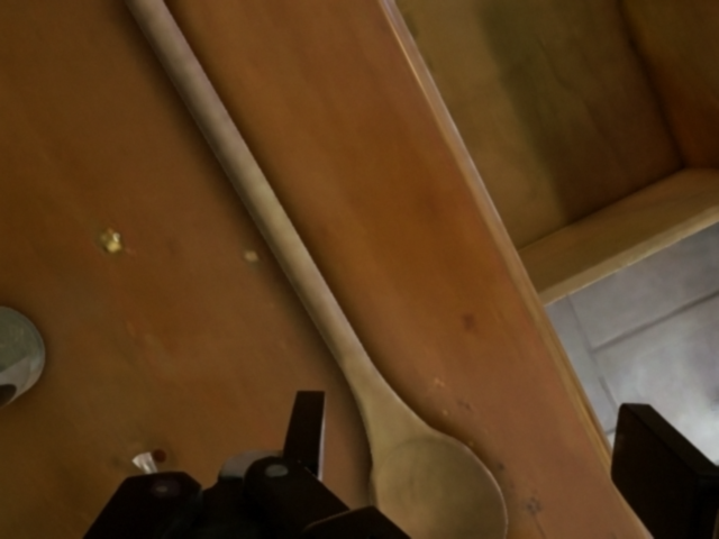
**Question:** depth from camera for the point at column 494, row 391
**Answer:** Relative to the camera, the point at column 494, row 391 sits at a depth of 0.294 m.

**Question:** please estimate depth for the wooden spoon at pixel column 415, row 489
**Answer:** The distance between the lens and the wooden spoon at pixel column 415, row 489 is 0.294 m.

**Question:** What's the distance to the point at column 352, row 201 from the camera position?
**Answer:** The point at column 352, row 201 appears at a camera distance of 0.279 m.

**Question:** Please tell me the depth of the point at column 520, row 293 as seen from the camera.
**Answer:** The camera is separated from the point at column 520, row 293 by 0.286 m.

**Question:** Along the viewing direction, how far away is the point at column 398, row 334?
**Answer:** The camera's distance to the point at column 398, row 334 comes out to 0.290 m.

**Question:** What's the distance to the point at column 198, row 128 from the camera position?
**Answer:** The estimated depth of the point at column 198, row 128 from the camera is 0.274 m.

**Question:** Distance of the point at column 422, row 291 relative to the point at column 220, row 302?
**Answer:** The point at column 422, row 291 lies at a distance from the point at column 220, row 302 of about 0.090 m.

